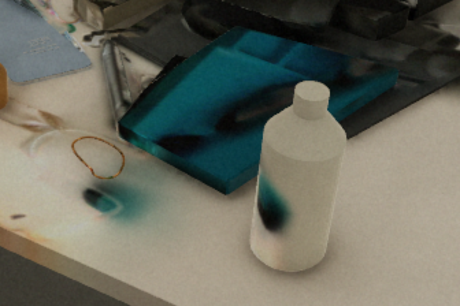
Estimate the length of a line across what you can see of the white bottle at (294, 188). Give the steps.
Real size ~ 5.3 cm
Edge pixels: (257, 183), (336, 195)
Size in the image = sqrt((336 - 257)**2 + (195 - 183)**2) = 80 px
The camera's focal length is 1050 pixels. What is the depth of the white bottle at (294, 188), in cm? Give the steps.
Depth = focal length * real size / size in the image = 1050 * 5.3 / 80 = 69.6 cm
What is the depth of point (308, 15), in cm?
92.5
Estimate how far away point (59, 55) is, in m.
0.881
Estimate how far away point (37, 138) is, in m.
0.796
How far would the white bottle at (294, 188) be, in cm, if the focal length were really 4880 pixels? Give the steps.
Depth = focal length * real size / size in the image = 4880 * 5.3 / 80 = 323.3 cm
